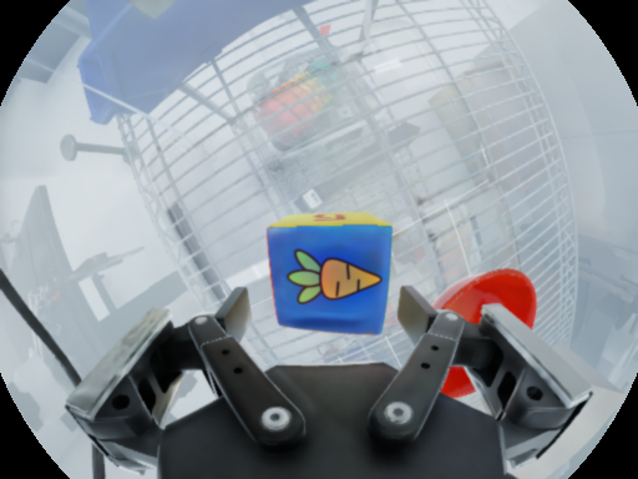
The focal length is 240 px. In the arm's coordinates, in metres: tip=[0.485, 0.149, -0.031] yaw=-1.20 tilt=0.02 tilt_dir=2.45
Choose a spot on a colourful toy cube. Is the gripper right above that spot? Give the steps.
Colourful toy cube: at (315, 295)
Going straight down, the gripper lands at: (324, 291)
Gap right in the picture ~ -0.006 m
Gap up in the picture ~ -0.003 m
Picture right, in the arm's axes = (cos(yaw), sin(yaw)) = (cos(-1.20), sin(-1.20)) = (0.362, -0.932)
Picture up, in the arm's axes = (-sin(yaw), cos(yaw)) = (0.932, 0.362)
Move = gap right * picture right + gap up * picture up = -0.006 * (0.362, -0.932) + (-0.003) * (0.932, 0.362) = (-0.005, 0.005) m
New position = tip + move = (0.485, 0.149) + (-0.005, 0.005) = (0.480, 0.154) m
Distance to move = sqrt((-0.005)**2 + 0.005**2) = 0.007 m
Lined up (within 0.02 m)? 0.007 < 0.02, so yes
